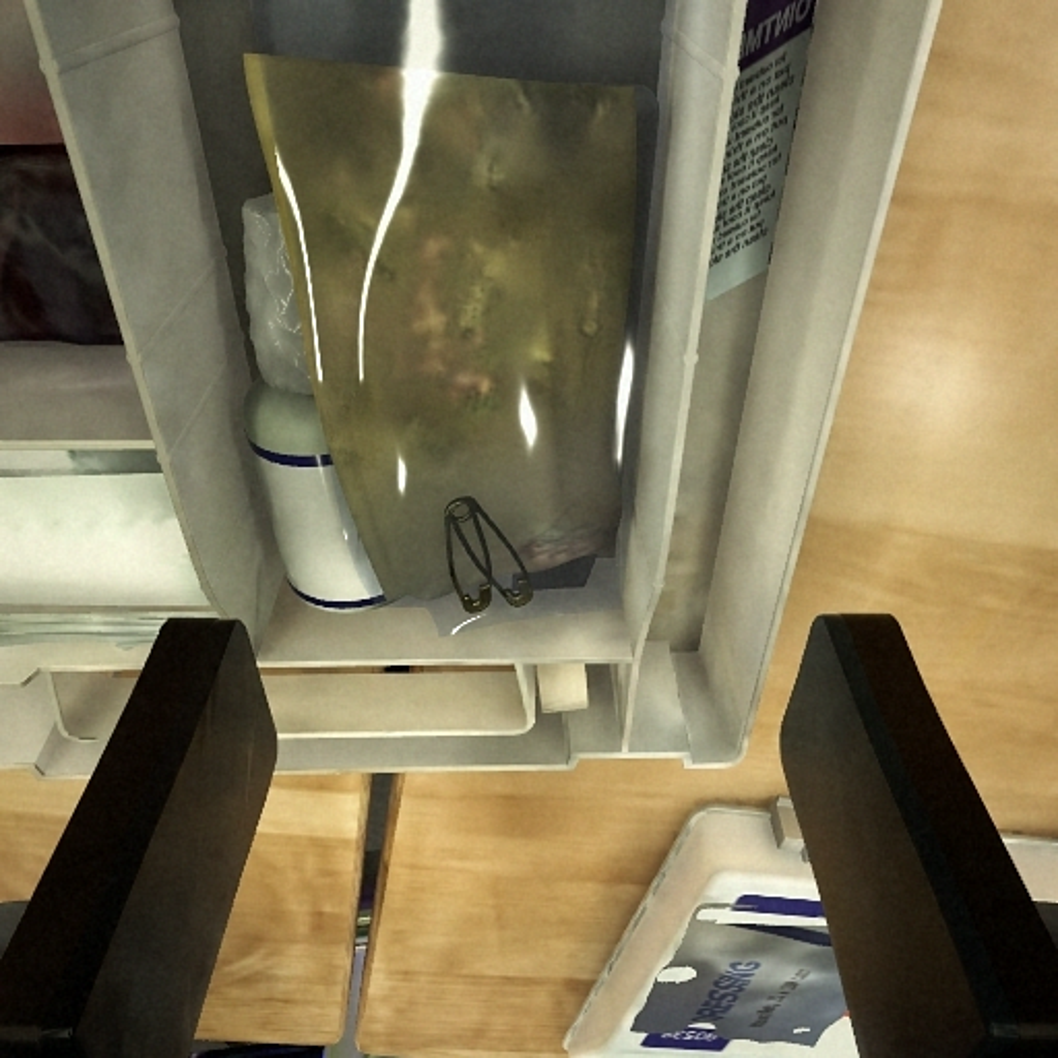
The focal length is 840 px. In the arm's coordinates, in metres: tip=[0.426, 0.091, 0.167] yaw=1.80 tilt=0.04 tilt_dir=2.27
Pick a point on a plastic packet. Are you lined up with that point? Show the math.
Plastic packet: pixel (443, 199)
Spot straight below the gripper: (516, 327)
Offset right in the picture ~ -0.012 m
Offset up in the picture ~ 0.023 m
Picture right, in the arm's axes = (cos(yaw), sin(yaw)) = (cos(1.80), sin(1.80)) = (-0.227, 0.974)
Picture up, in the arm's axes = (-sin(yaw), cos(yaw)) = (-0.974, -0.227)
Move = offset right * picture right + offset up * picture up = -0.012 * (-0.227, 0.974) + 0.023 * (-0.974, -0.227) = (-0.020, -0.017) m
New position = tip + move = (0.426, 0.091) + (-0.020, -0.017) = (0.406, 0.074) m
Distance to move = sqrt((-0.020)**2 + (-0.017)**2) = 0.026 m
Lined up (within 0.02 m)? 0.026 >= 0.02, so no
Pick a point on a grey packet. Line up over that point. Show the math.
Grey packet: pixel (804, 990)
Spot straight below the gripper: (516, 327)
Offset right in the picture ~ 0.107 m
Offset up in the picture ~ -0.271 m
Picture right, in the arm's axes = (cos(yaw), sin(yaw)) = (cos(1.80), sin(1.80)) = (-0.227, 0.974)
Picture up, in the arm's axes = (-sin(yaw), cos(yaw)) = (-0.974, -0.227)
Move = offset right * picture right + offset up * picture up = 0.107 * (-0.227, 0.974) + (-0.271) * (-0.974, -0.227) = (0.240, 0.166) m
New position = tip + move = (0.426, 0.091) + (0.240, 0.166) = (0.666, 0.257) m
Distance to move = sqrt(0.240**2 + 0.166**2) = 0.292 m
Lined up already (within 0.02 m)? 0.292 >= 0.02, so no
